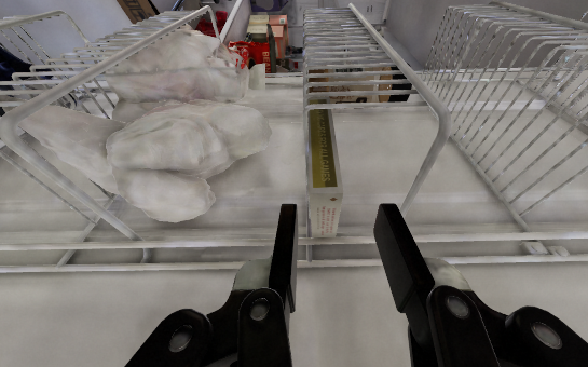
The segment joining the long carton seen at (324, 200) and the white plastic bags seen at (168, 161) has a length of 0.13 metres.
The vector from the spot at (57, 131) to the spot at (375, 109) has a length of 0.35 metres.
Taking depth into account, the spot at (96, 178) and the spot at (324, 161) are 0.20 metres apart.
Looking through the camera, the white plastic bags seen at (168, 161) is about 0.17 metres away.
